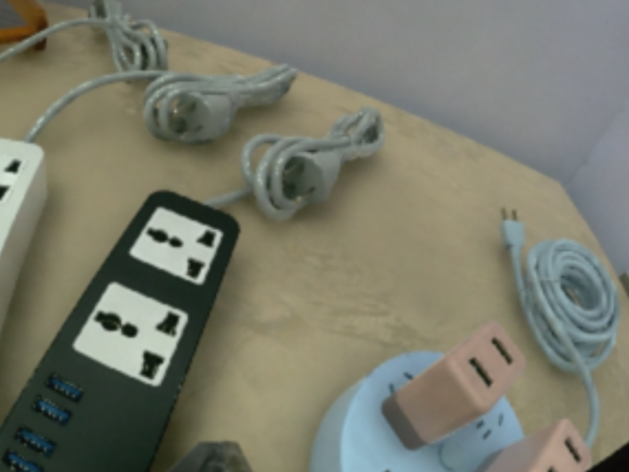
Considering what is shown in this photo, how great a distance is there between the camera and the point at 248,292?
208mm

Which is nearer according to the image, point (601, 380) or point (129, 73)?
point (129, 73)

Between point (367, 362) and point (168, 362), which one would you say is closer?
point (168, 362)

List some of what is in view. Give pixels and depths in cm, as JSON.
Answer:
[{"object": "black power strip", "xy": [155, 325], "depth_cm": 14.0}, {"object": "pink plug", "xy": [442, 409], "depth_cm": 13.0}]

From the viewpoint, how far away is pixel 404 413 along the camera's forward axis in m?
0.144

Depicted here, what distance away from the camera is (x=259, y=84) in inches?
11.84

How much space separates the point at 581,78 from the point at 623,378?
16.08 inches

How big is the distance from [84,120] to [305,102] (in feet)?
0.731

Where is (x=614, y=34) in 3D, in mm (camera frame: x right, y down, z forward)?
(455, -259, 419)

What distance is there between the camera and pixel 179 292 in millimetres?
154

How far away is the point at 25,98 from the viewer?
0.230 metres

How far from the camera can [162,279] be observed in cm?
15.5

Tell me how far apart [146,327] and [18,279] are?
3.04 inches

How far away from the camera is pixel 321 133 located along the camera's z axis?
1.173ft

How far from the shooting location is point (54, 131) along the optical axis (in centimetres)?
22.2

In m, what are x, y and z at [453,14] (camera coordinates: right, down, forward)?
(0.181, -0.258, 0.416)

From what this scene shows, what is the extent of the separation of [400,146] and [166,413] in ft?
1.154

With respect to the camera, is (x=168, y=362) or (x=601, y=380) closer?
(x=168, y=362)
